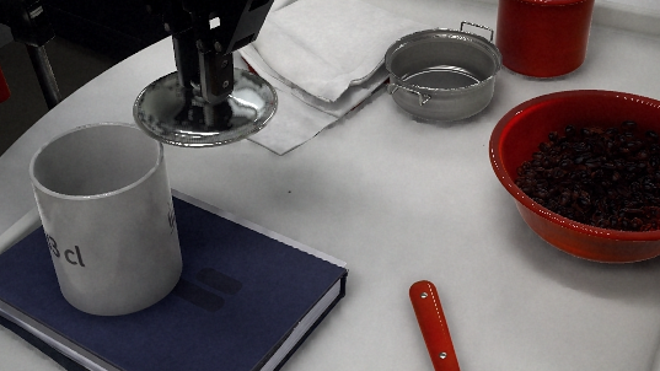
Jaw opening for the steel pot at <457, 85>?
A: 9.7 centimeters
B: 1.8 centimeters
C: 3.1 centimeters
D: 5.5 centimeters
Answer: A
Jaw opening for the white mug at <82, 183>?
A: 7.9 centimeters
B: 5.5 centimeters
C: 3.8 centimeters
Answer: A
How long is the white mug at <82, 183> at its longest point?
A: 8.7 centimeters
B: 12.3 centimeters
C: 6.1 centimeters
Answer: B
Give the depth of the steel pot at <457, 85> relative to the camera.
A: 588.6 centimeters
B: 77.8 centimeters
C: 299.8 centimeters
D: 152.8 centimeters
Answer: B
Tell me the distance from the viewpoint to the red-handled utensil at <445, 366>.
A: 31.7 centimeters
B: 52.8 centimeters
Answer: B
